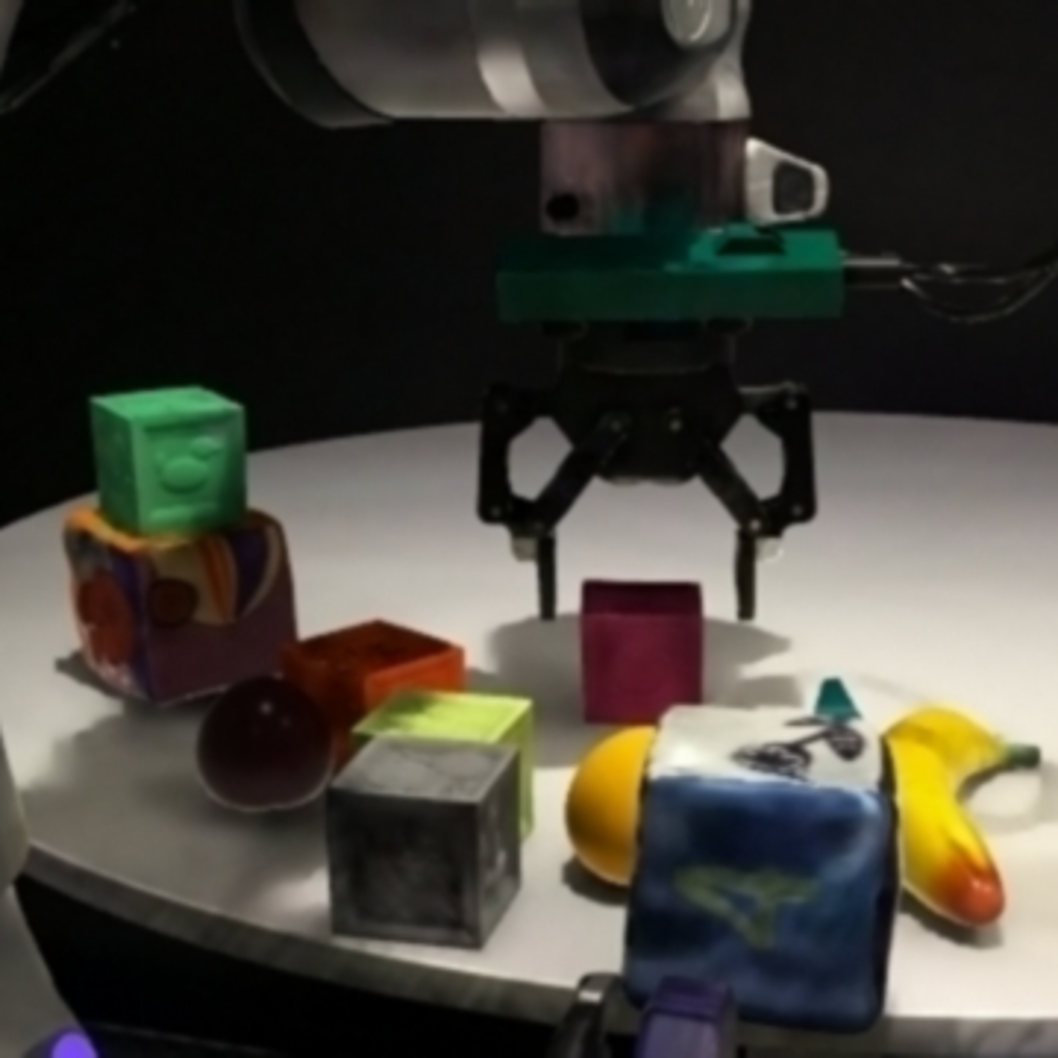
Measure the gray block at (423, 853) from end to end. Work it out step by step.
True size ≈ 7.5 cm
Edge pixels: (423, 738), (423, 943)
Apparent size = 943 - 738 = 205 px
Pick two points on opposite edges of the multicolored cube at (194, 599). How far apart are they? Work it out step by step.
True size ≈ 10.3 cm
Edge pixels: (73, 612), (293, 590)
Apparent size = √((293 - 73)² + (612 - 590)²) = 221 px
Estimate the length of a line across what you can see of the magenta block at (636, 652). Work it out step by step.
True size ≈ 5.2 cm
Edge pixels: (582, 652), (701, 652)
Apparent size = 701 - 582 = 119 px
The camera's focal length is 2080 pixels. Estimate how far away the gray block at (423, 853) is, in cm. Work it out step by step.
Distance from the camera = focal length × true size / apparent size = 2080 × 7.5 / 205 = 76.1 cm
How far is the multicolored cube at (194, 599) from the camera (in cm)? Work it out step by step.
Distance from the camera = focal length × true size / apparent size = 2080 × 10.3 / 221 = 96.9 cm
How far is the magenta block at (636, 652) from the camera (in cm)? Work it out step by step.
Distance from the camera = focal length × true size / apparent size = 2080 × 5.2 / 119 = 90.9 cm
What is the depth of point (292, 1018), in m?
2.07
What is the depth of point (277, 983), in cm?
206.7
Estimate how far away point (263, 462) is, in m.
1.44
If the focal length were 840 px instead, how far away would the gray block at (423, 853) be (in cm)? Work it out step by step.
Distance from the camera = focal length × true size / apparent size = 840 × 7.5 / 205 = 30.7 cm
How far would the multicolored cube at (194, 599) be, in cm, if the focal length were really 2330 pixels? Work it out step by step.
Distance from the camera = focal length × true size / apparent size = 2330 × 10.3 / 221 = 108.6 cm
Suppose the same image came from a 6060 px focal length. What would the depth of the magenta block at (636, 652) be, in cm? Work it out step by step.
Distance from the camera = focal length × true size / apparent size = 6060 × 5.2 / 119 = 264.8 cm
